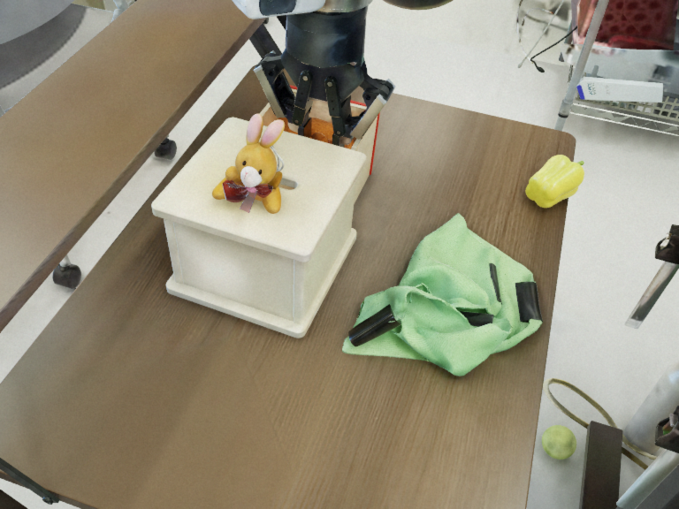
How long would a straight line from the tennis ball at (x=560, y=436) to the green cloth at (x=438, y=315) be, in millimeters? Number only. 792
From this vantage point, how far off is the yellow bell pepper at (x=547, y=184), in millimeters? Number only. 741
What's the camera's distance to the green cloth at (x=438, y=315), in millimeters? Number only. 618
